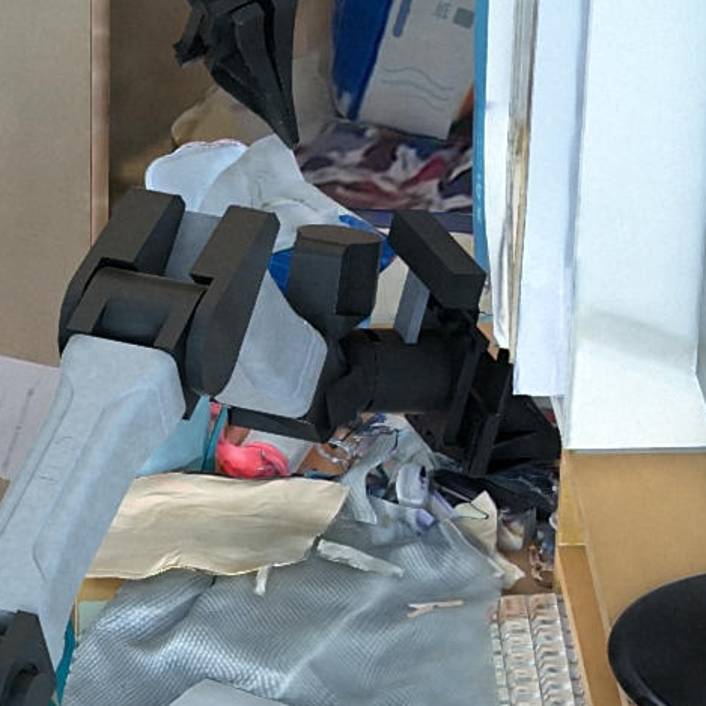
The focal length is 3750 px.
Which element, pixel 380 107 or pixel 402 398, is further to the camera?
pixel 380 107

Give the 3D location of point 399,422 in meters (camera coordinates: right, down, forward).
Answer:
(0.033, 0.048, 2.610)

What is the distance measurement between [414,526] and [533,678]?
209 mm

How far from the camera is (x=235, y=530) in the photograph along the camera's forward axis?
96.25 inches

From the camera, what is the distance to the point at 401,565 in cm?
241.8

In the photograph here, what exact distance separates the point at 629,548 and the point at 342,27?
157.4cm

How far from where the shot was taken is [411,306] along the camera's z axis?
8.068 feet

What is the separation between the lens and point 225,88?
103.25 inches

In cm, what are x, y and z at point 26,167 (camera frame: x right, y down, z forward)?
(-29.9, -17.0, 343.2)

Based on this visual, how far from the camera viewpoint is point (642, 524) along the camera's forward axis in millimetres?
2263

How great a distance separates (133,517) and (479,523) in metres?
0.230

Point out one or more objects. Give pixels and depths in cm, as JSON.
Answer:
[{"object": "beige cloth", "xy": [216, 542], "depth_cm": 242.3}]

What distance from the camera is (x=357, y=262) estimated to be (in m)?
2.422

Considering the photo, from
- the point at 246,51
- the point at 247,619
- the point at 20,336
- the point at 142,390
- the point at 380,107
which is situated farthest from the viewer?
the point at 380,107

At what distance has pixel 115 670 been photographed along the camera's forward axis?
2.329 metres

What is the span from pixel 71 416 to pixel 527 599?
426mm

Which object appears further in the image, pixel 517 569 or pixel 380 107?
pixel 380 107

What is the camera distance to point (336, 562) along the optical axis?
95.19 inches
